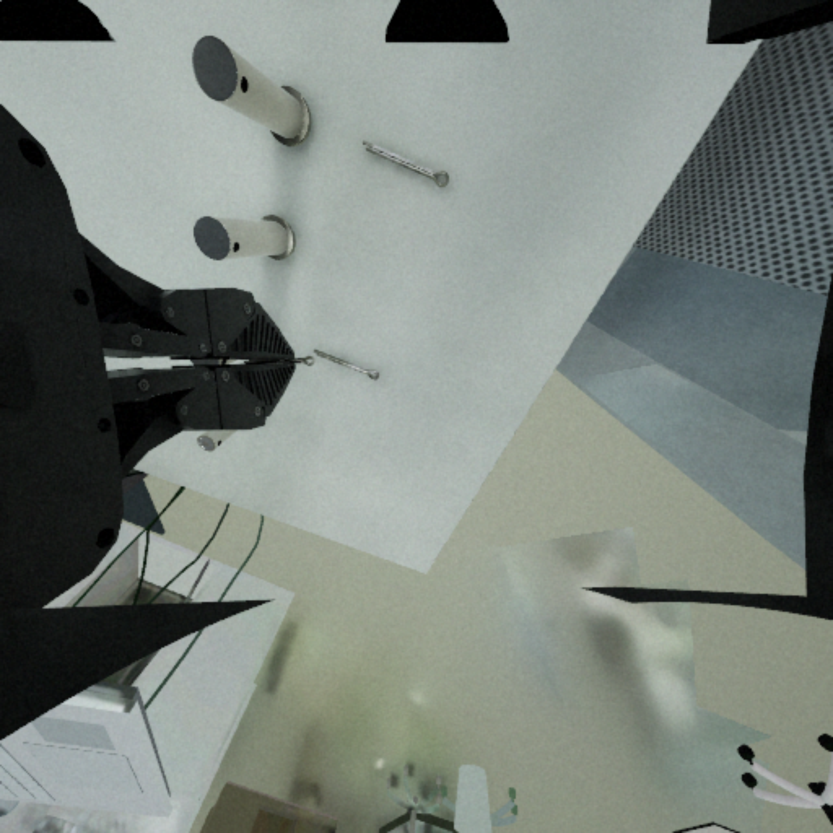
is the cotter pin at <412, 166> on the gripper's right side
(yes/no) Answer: yes
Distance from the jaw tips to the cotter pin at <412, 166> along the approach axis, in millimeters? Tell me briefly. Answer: About 16 mm.
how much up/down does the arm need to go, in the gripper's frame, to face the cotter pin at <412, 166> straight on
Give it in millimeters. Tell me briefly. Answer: Estimate: 110 mm up.
